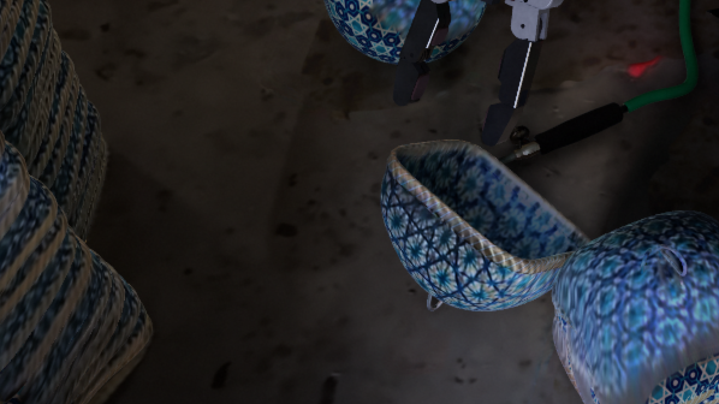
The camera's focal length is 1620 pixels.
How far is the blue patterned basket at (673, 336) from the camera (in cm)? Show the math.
Physical size ≈ 20.4 cm
Edge pixels: (622, 227), (707, 397)
Size in pixels = √((707 - 622)² + (397 - 227)²) = 190 px
Depth = focal length · physical size / size in pixels = 1620 · 20.4 / 190 = 173.9 cm
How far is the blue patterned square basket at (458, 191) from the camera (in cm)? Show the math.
Physical size ≈ 21.9 cm
Edge pixels: (386, 170), (538, 296)
Size in pixels = √((538 - 386)² + (296 - 170)²) = 197 px
Depth = focal length · physical size / size in pixels = 1620 · 21.9 / 197 = 180.1 cm
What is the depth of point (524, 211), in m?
1.927
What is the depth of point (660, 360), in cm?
168.6
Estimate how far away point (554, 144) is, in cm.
200.6
